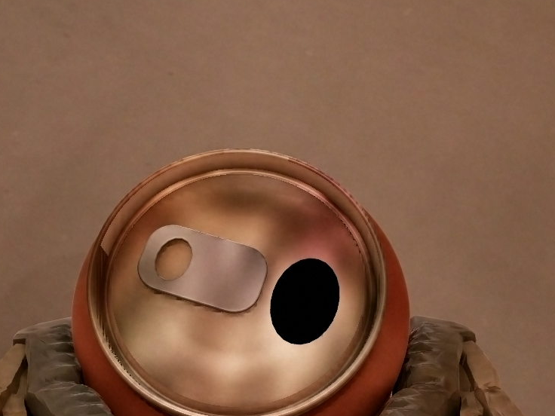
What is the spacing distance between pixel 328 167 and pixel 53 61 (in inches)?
4.82

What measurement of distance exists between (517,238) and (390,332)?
0.16 metres

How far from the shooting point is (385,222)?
30.0 centimetres

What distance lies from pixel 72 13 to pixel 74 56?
24mm

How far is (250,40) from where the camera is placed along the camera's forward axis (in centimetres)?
34.0

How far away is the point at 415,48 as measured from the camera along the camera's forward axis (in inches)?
13.35

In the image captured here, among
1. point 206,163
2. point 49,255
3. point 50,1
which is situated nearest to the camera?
point 206,163

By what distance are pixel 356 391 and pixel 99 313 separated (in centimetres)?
4.9

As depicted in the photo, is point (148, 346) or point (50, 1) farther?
point (50, 1)

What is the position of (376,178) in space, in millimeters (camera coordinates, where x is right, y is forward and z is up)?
(37, 308, 11)

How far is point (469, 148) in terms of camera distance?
316 mm

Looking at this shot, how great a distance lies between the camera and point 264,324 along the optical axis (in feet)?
0.49

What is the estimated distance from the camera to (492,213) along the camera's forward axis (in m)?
0.30

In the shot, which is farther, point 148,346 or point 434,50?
point 434,50

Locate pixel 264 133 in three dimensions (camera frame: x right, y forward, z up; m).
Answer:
(-0.005, 0.318, 0.029)

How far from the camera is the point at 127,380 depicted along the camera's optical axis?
140mm

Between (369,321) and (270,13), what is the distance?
0.730ft

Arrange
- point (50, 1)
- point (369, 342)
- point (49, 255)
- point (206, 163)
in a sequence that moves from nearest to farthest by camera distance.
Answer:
point (369, 342) < point (206, 163) < point (49, 255) < point (50, 1)

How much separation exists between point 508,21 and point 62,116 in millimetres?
190

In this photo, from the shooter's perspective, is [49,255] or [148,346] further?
[49,255]

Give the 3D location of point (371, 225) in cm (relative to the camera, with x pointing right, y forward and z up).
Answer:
(1.8, 15.5, -0.3)

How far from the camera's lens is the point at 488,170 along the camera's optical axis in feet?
1.02

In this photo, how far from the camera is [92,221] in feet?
0.98
